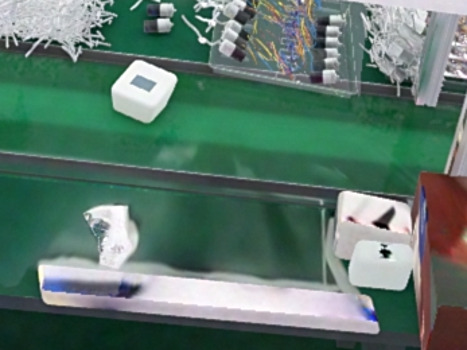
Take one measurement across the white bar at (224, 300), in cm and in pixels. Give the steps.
True span: about 56.2 cm
Edges: (40, 284), (376, 314)
Span in pixels = sqrt((376 - 40)^2 + (314 - 284)^2) = 337 px
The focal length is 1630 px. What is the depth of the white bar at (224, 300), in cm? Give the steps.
Distance = focal length * true span / span in pixels = 1630 * 56.2 / 337 = 271.8 cm
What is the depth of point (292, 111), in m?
3.223
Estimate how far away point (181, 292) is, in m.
2.710
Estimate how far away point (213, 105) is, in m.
3.188
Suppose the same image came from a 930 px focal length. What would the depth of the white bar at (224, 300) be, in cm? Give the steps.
Distance = focal length * true span / span in pixels = 930 * 56.2 / 337 = 155.1 cm
